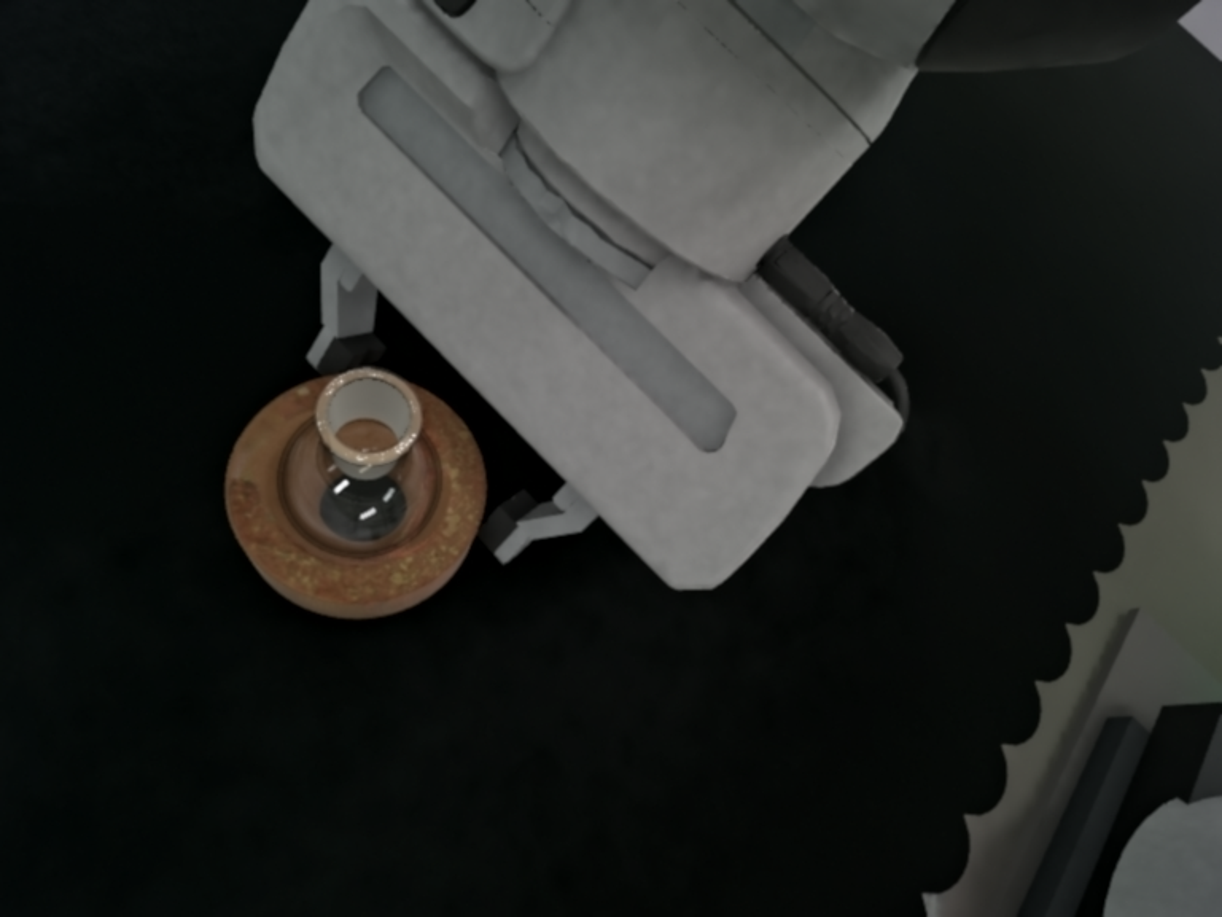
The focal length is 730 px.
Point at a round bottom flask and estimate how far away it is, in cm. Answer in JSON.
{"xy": [373, 438], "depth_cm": 25.4}
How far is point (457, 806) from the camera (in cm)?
23.7
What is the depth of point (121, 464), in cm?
24.5
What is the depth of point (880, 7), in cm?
8.9
